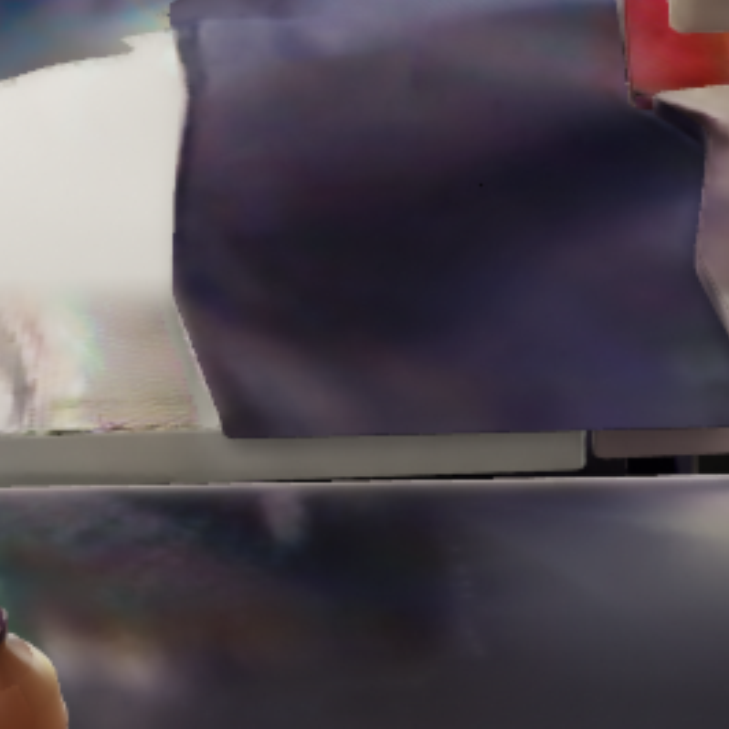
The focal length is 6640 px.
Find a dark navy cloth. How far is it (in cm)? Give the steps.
Position in the image: (491, 204)
Opposite edges: (175, 160), (700, 147)
Size in the image = √((700 - 175)² + (160 - 147)²) = 525 px
True size ≈ 32.0 cm
Distance from the camera = focal length · true size / size in the image = 6640 · 32.0 / 525 = 404.7 cm
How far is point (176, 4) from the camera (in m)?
4.20
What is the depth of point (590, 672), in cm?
359.6
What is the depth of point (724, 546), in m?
3.68
